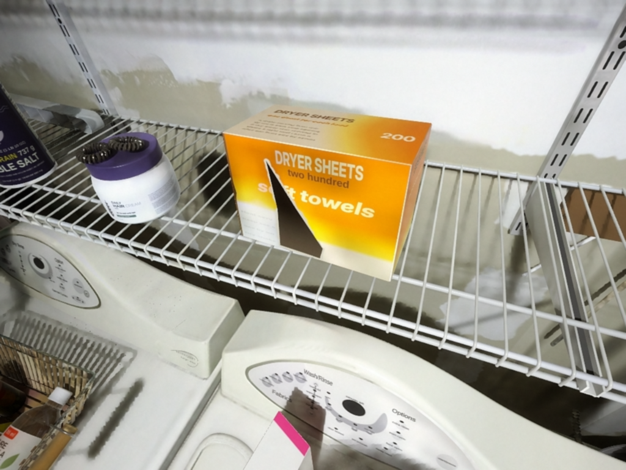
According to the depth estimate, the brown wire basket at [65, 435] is 41.1 cm from the camera.
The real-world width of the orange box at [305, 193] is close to 18.5 cm.
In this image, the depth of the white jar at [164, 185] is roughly 42.0 cm.
